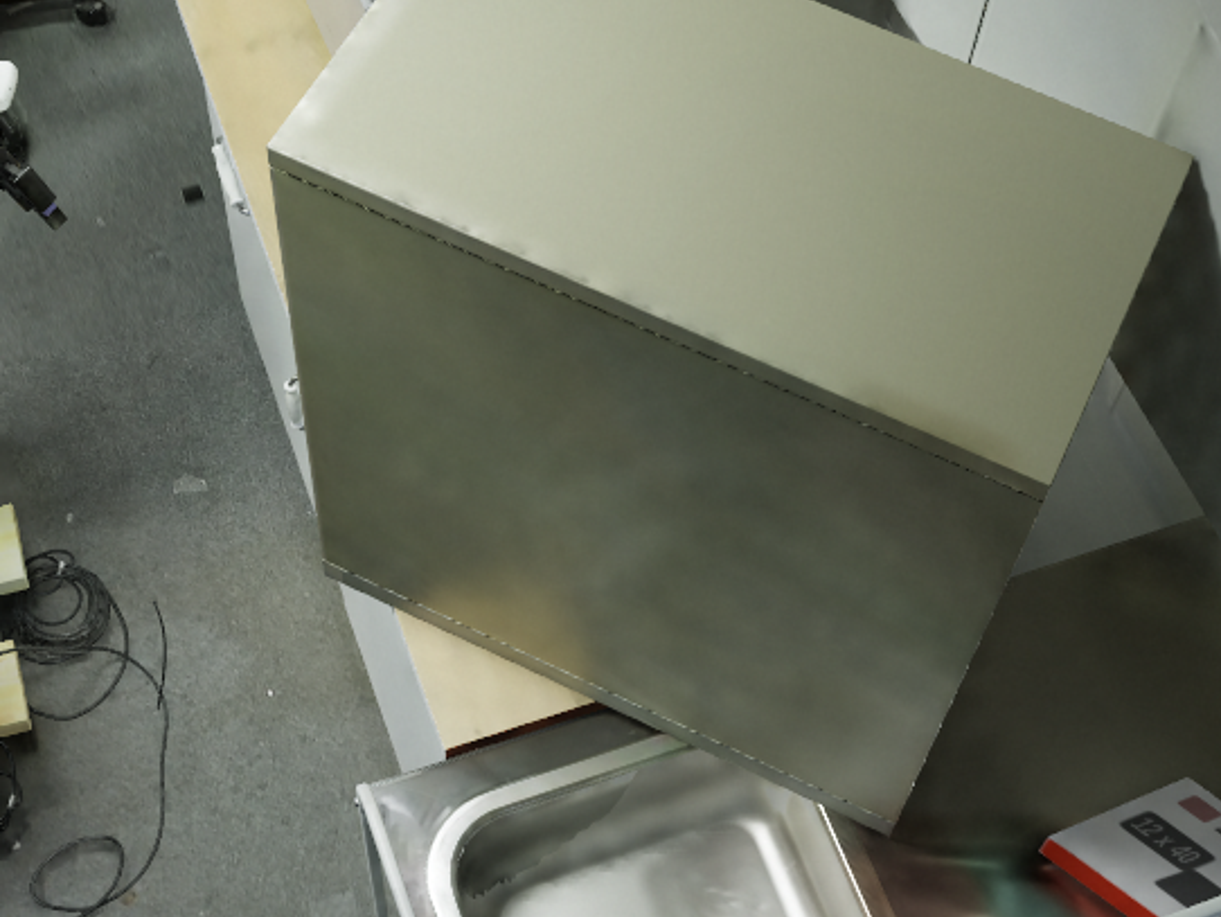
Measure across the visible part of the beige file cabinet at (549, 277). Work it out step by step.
Real size ≈ 70.8 cm
Edge pixels: (268, 152), (1045, 497)
Size in pixels = √((1045 - 268)² + (497 - 152)²) = 850 px
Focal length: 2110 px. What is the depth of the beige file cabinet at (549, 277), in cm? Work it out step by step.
Depth = focal length · real size / size in pixels = 2110 · 70.8 / 850 = 175.8 cm
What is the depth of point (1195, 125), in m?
1.85
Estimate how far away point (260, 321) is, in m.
3.33
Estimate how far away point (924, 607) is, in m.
1.91
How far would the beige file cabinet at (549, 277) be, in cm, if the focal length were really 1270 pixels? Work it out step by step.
Depth = focal length · real size / size in pixels = 1270 · 70.8 / 850 = 105.8 cm
